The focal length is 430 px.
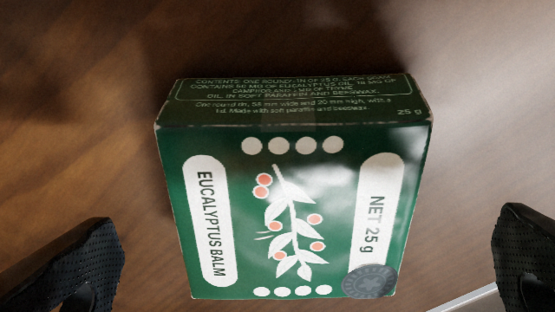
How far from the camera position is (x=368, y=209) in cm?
10.7

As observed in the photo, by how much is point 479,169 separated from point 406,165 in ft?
0.147

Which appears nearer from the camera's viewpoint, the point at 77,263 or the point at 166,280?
the point at 77,263

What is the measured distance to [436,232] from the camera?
146 mm

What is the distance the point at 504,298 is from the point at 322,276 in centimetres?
4.6

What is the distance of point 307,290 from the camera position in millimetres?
125

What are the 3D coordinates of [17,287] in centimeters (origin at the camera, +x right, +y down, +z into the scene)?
(-4.2, 2.1, 6.9)

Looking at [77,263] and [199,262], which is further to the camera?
[199,262]

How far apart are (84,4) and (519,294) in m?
0.118

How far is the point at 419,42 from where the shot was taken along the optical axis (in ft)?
0.355

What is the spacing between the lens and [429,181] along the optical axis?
0.438 ft

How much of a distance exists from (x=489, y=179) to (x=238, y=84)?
3.29 inches

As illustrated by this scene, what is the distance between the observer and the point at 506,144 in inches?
4.92

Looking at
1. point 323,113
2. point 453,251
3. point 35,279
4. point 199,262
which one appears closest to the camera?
point 35,279

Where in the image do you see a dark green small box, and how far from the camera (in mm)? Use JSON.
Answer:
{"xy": [259, 166], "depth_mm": 99}

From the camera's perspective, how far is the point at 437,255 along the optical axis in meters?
0.152

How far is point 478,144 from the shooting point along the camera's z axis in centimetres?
12.5

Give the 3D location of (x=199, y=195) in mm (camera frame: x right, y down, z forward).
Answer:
(-19, 10, 105)
